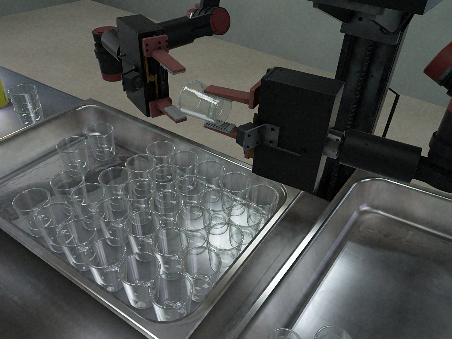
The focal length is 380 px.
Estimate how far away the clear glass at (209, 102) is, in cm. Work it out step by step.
Physical size ~ 7.3 cm
Edges: (180, 93), (231, 109)
Apparent size = sqrt((231 - 180)**2 + (109 - 93)**2) = 53 px
Depth = focal length * physical size / apparent size = 380 * 7.3 / 53 = 52.3 cm
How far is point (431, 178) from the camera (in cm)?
40.5
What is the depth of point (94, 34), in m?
0.720
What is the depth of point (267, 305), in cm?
43.9
